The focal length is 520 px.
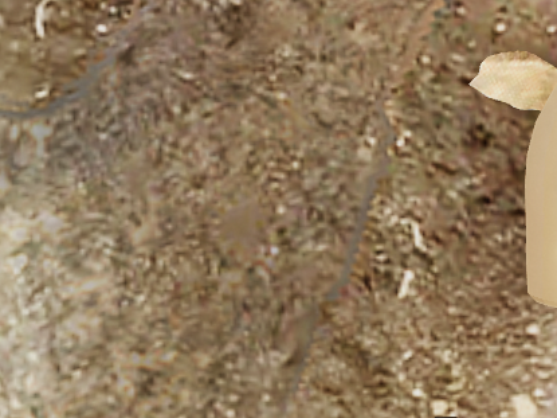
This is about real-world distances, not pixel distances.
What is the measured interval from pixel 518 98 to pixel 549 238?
0.231ft

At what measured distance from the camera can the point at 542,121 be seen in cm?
23.1

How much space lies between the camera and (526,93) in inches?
9.88

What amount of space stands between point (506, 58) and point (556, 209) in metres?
0.079

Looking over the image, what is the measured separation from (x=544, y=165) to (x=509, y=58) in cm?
6.0

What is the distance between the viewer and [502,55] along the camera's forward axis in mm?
250

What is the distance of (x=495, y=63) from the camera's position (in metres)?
0.251

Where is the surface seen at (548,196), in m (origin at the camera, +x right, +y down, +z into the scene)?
(0.116, -0.005, 0.223)

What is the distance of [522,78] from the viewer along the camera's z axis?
0.826 ft

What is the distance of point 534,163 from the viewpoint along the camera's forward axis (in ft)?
0.757

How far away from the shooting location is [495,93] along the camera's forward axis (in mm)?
250

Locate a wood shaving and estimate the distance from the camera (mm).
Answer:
(521, 86), 251 mm

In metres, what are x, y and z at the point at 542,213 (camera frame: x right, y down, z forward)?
(0.115, 0.002, 0.226)

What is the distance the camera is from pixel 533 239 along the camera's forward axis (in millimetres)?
233

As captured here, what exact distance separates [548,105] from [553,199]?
0.143ft
